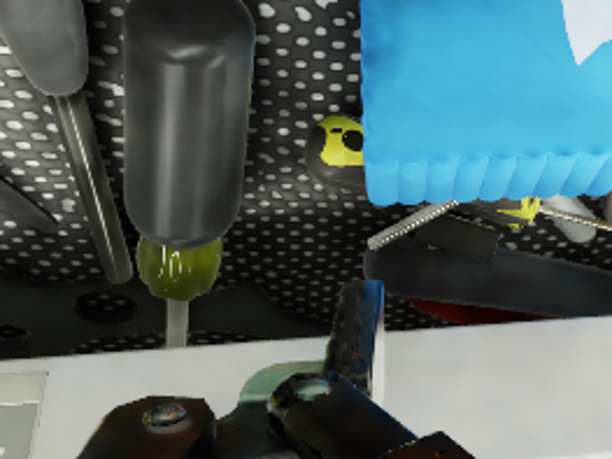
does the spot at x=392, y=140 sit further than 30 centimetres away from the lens No
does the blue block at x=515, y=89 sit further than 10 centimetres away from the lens Yes
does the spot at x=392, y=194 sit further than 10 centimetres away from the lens Yes
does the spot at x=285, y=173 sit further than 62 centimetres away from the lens No
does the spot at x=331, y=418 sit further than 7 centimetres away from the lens Yes
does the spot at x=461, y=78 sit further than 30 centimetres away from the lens No
